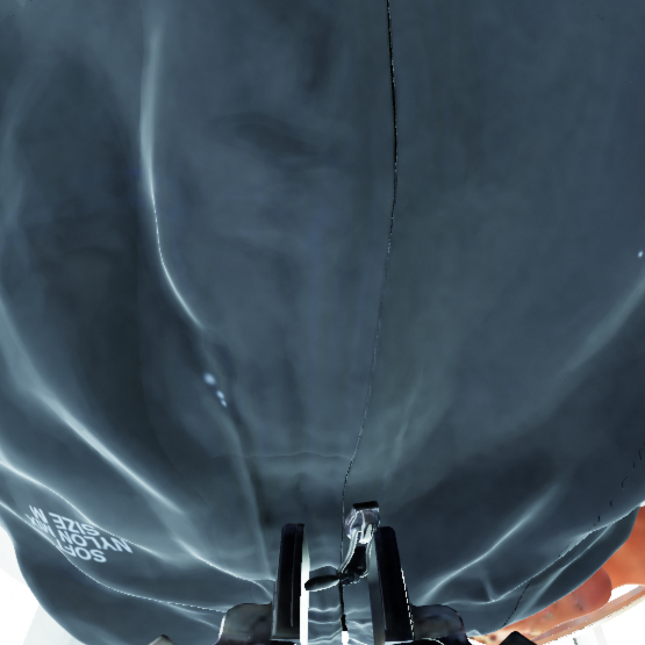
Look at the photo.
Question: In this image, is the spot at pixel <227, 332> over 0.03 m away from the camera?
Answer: yes

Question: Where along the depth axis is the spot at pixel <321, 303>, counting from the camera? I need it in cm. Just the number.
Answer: 5.6

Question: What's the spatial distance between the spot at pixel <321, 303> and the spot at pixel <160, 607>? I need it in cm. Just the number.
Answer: 19.0

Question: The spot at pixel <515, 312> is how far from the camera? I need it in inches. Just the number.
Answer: 2.7

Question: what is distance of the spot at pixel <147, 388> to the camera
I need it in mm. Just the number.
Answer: 66

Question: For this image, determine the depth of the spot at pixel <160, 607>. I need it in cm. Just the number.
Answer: 12.5

